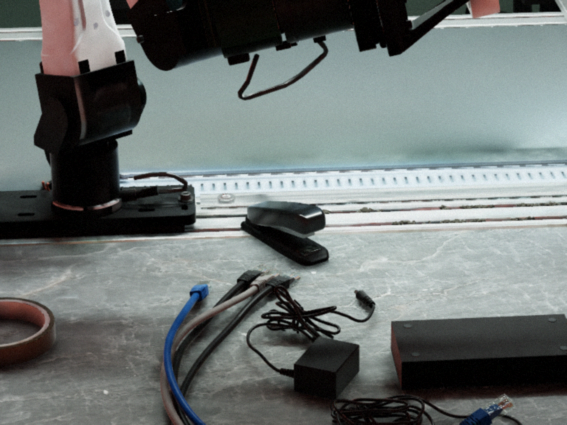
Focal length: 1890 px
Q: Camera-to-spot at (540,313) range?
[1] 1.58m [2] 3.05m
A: 1
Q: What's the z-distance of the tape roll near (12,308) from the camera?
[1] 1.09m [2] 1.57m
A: 2
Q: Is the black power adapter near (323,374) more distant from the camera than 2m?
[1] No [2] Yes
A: 1
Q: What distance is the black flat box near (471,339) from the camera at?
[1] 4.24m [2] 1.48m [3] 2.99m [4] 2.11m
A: 2
